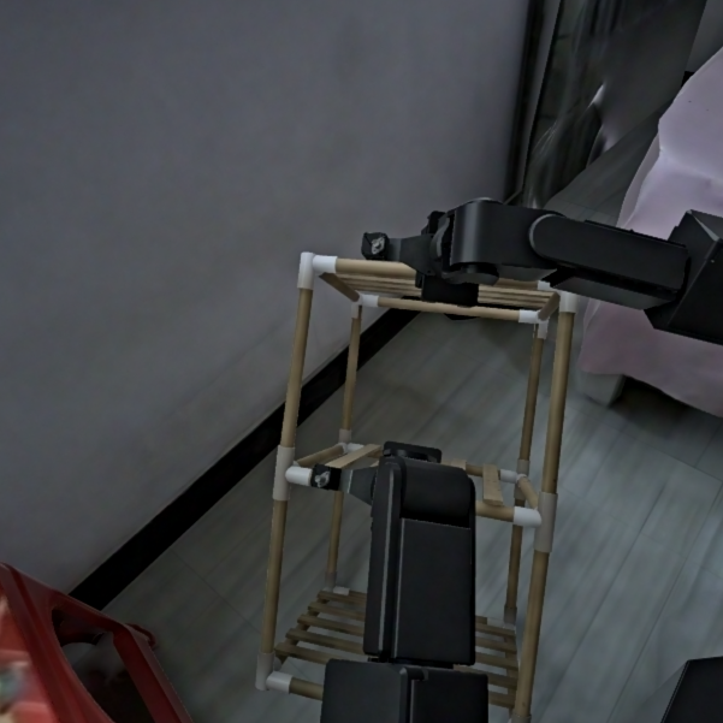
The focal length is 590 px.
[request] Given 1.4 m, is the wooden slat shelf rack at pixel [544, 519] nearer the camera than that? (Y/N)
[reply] Y
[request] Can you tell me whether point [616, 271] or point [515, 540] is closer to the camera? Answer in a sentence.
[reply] Point [616, 271] sits closer.
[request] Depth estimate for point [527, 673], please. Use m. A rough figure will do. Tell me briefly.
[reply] Roughly 0.67 m.
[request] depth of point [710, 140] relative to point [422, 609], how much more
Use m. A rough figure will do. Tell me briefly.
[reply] 0.55 m.
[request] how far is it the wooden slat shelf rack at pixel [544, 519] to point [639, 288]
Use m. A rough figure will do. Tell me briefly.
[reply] Best guess: 0.29 m.
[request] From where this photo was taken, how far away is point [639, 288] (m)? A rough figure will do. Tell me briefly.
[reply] Estimated at 0.55 m.
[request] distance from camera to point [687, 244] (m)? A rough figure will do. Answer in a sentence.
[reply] It's about 0.56 m away.
